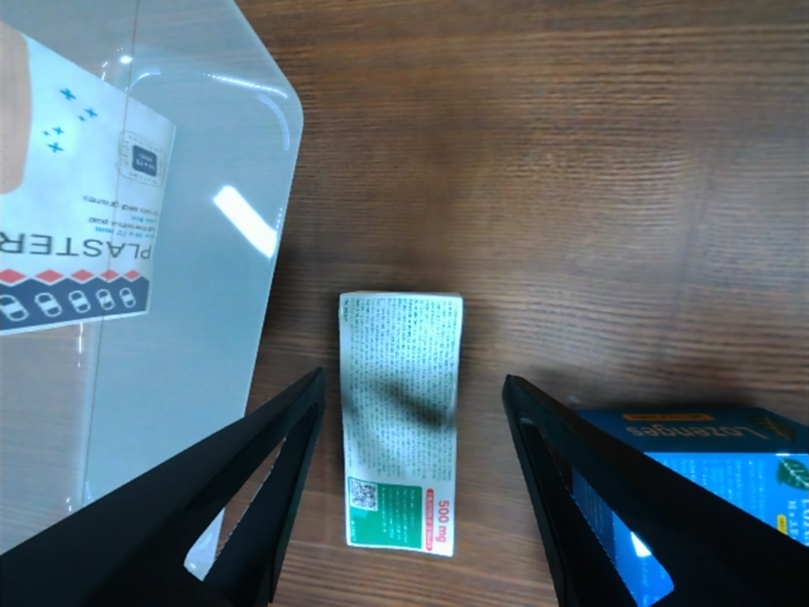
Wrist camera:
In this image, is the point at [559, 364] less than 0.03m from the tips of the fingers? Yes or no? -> no
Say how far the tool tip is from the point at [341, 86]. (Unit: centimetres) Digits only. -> 14.0
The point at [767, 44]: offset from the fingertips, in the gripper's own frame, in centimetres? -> right: 13.4 / up: 12.2 / forward: 6.0
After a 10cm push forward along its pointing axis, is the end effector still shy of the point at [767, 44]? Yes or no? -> no
